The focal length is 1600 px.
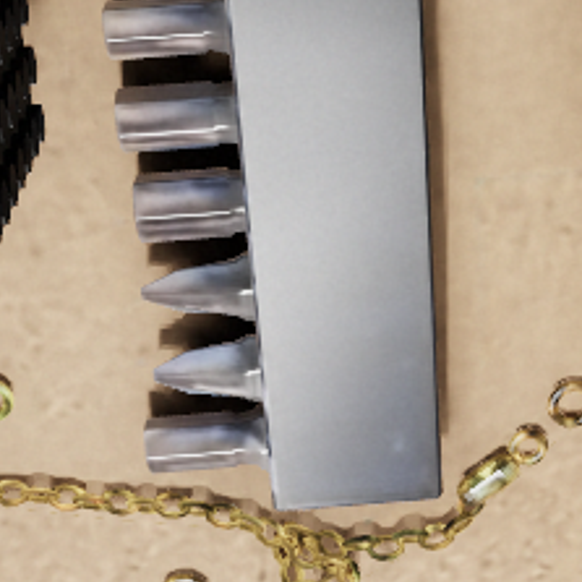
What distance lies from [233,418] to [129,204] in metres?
0.023

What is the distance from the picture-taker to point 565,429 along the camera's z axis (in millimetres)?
167

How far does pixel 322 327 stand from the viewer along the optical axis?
0.151m

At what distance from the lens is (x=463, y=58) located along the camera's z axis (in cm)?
15.2

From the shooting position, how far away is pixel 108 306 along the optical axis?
0.527ft

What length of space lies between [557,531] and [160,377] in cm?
4.7

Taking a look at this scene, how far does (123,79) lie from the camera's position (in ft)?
0.499

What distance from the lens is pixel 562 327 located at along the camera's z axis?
16.2 centimetres

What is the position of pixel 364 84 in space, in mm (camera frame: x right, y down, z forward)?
(6, -18, 142)

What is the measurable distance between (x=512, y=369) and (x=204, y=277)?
3.4cm

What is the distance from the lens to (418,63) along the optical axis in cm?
14.1

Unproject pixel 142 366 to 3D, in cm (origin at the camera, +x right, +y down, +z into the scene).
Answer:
(-1.5, 0.8, 16.3)

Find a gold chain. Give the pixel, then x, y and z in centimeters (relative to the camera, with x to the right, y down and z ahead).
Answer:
(494, 478), at (2.1, 1.9, 16.5)

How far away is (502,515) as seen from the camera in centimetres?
17.1
